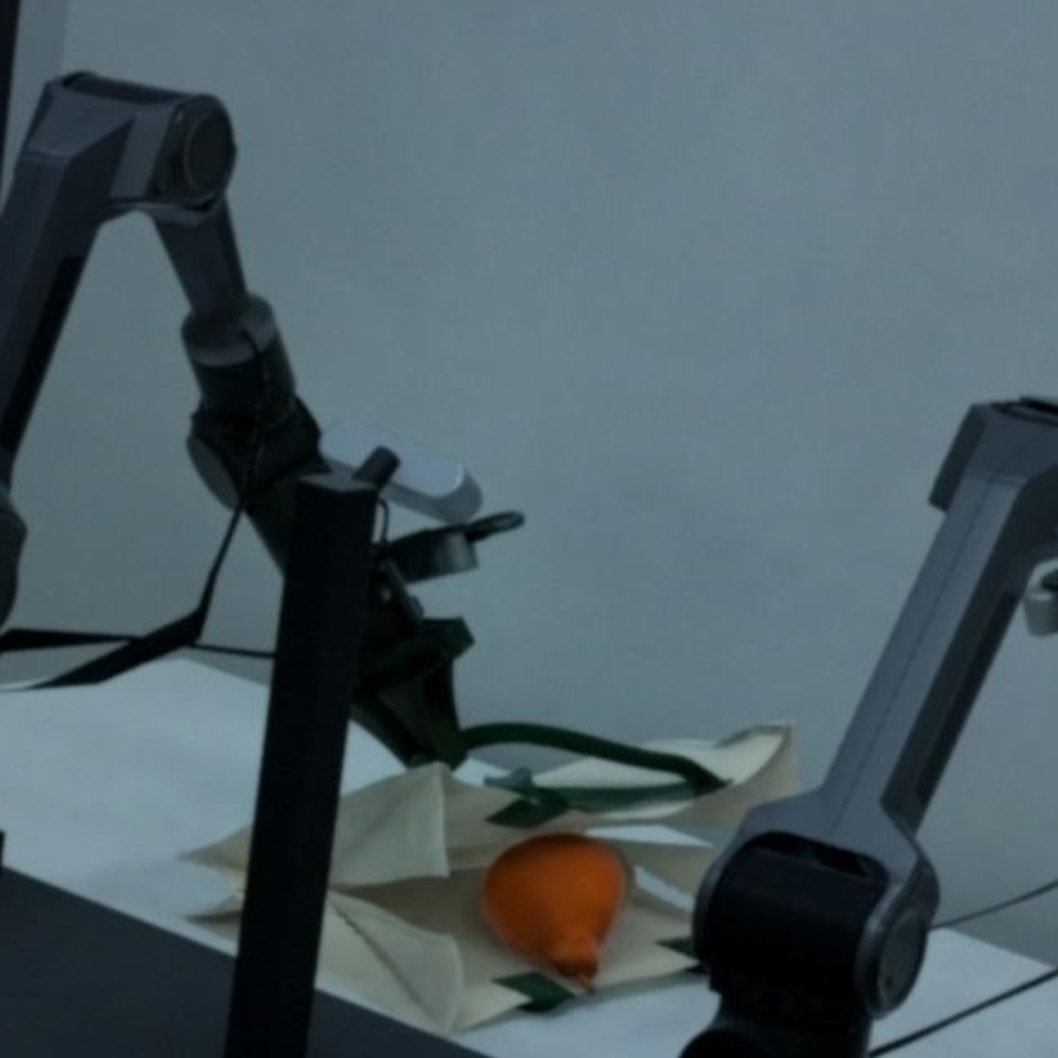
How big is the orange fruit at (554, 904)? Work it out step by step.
Physical span: about 8.2 cm
Endpoints: (482, 883), (614, 923)
Span in pixels = sqrt((614 - 482)^2 + (923 - 883)^2) = 138 px
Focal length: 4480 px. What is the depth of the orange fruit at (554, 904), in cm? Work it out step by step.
Depth = focal length * physical span / span in pixels = 4480 * 8.2 / 138 = 266.2 cm
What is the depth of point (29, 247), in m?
2.42
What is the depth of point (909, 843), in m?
2.04
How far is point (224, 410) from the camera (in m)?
2.65
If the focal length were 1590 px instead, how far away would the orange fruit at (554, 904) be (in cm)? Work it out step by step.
Depth = focal length * physical span / span in pixels = 1590 * 8.2 / 138 = 94.5 cm
